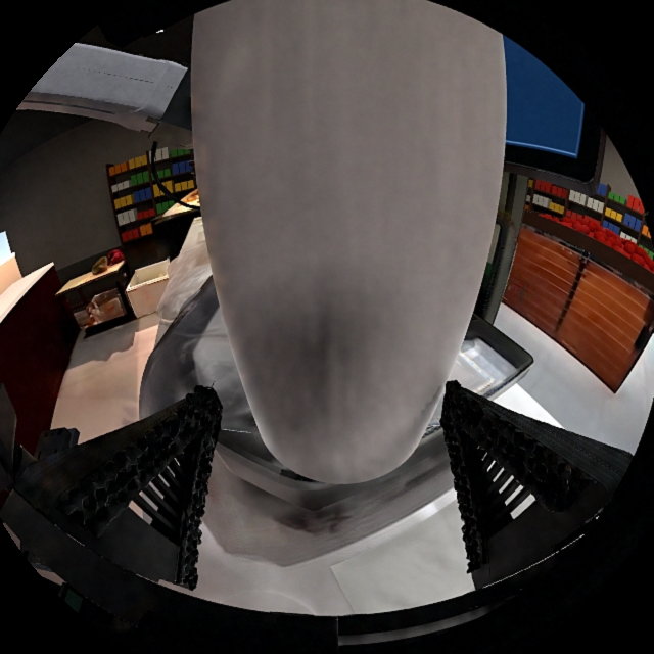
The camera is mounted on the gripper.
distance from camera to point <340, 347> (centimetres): 6.9
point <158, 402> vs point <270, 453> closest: point <270, 453>
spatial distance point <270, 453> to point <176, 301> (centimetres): 52.5
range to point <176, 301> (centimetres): 54.1
